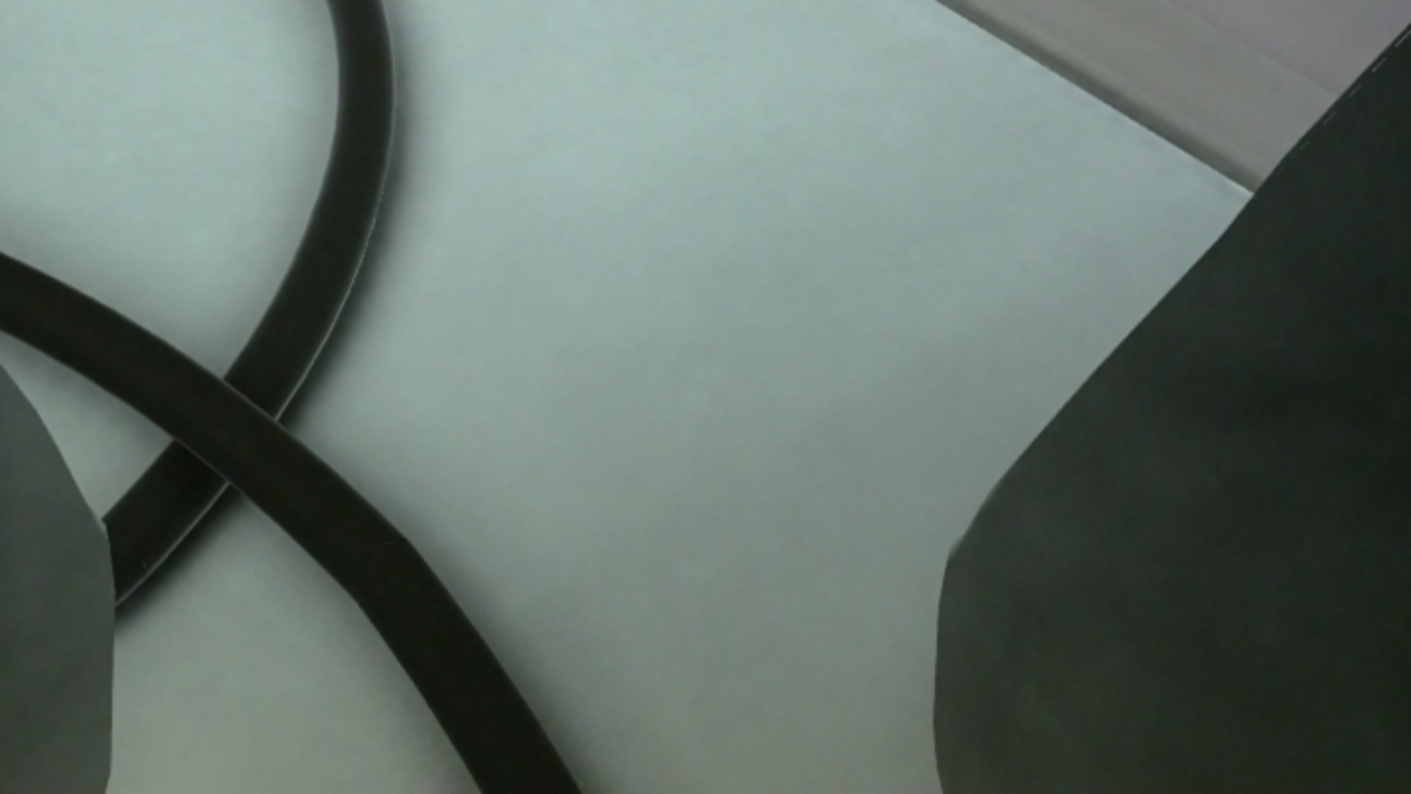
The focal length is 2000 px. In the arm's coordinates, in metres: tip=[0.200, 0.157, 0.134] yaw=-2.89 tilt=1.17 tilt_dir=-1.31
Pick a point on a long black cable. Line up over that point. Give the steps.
Long black cable: at (229, 446)
Spot straight below the gripper: below the image
Gap right in the image ≈ -0.022 m
Gap up in the image ≈ 0.047 m
Image right, in the arm's axes = (cos(yaw), sin(yaw)) = (cos(-2.89), sin(-2.89)) = (-0.969, -0.249)
Image up, in the arm's axes = (-sin(yaw), cos(yaw)) = (0.249, -0.969)
Move = gap right × image right + gap up × image up = -0.022 × (-0.969, -0.249) + 0.047 × (0.249, -0.969) = (0.033, -0.040) m
New position = tip + move = (0.200, 0.157) + (0.033, -0.040) = (0.233, 0.117) m
Length of the move = √(0.033² + (-0.040)²) = 0.052 m
Lined up already (within 0.02 m)? 0.052 ≥ 0.02, so no
